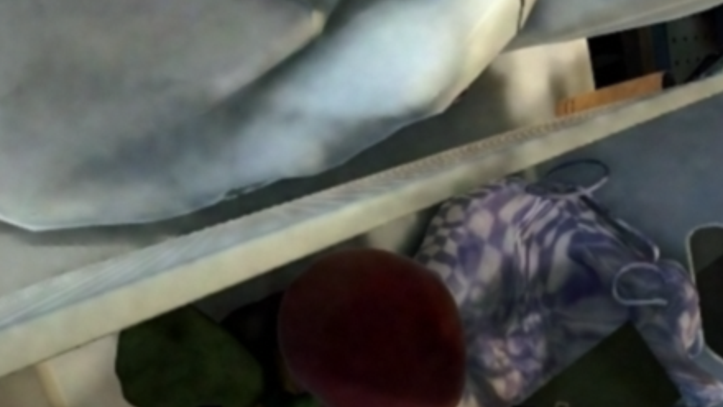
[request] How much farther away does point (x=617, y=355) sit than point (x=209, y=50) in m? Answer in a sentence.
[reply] The gap is 0.092 meters.
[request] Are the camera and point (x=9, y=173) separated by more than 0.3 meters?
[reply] No.
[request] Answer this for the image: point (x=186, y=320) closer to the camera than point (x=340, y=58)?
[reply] No.
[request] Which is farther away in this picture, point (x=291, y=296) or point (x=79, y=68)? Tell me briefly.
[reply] Point (x=291, y=296).
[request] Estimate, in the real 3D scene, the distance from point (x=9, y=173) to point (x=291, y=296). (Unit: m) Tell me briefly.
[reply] Straight line: 0.107 meters.
